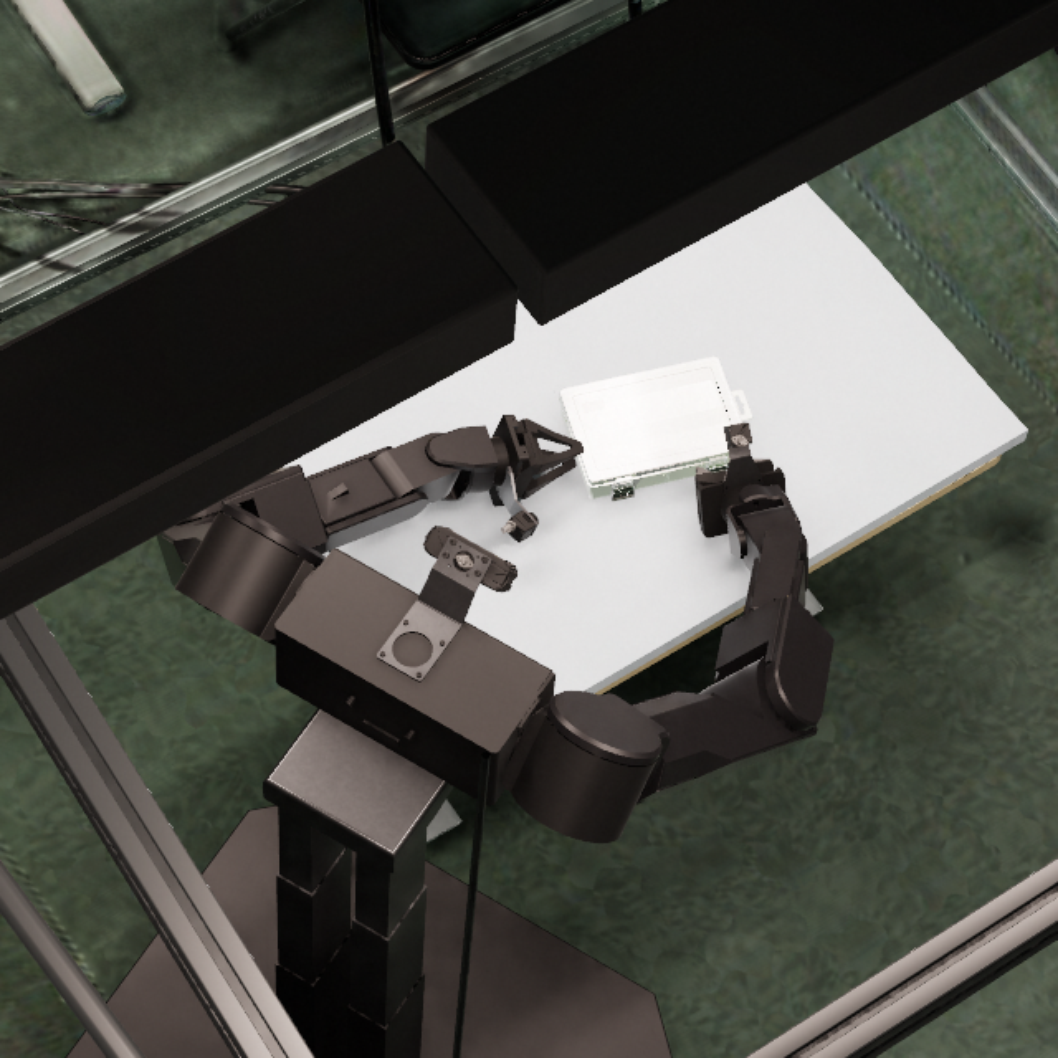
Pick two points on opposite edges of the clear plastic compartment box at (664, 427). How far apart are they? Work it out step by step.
True span ≈ 20.8 cm
Edge pixels: (583, 445), (750, 408)
Span in pixels = sqrt((750 - 583)^2 + (445 - 408)^2) = 171 px
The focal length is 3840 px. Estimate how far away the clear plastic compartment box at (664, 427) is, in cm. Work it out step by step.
Depth = focal length * true span / span in pixels = 3840 * 20.8 / 171 = 467.1 cm
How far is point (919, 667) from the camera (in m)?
5.12
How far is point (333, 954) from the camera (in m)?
4.22
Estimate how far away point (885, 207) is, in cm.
549.5
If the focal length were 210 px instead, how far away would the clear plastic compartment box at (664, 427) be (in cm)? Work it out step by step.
Depth = focal length * true span / span in pixels = 210 * 20.8 / 171 = 25.5 cm
